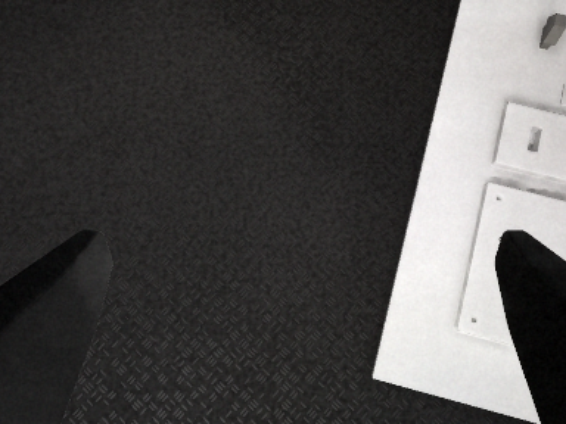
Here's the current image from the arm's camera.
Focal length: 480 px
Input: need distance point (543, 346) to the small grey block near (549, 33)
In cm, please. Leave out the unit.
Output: 34.4
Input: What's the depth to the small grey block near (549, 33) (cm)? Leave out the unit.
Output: 34.8
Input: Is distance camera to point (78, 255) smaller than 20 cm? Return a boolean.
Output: True
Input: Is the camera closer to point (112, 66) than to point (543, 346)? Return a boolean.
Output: False
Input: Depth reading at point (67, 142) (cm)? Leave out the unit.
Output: 38.6
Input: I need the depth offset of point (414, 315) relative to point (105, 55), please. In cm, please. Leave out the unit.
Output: -5.8
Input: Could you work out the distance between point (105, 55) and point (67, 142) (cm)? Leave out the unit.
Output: 7.7
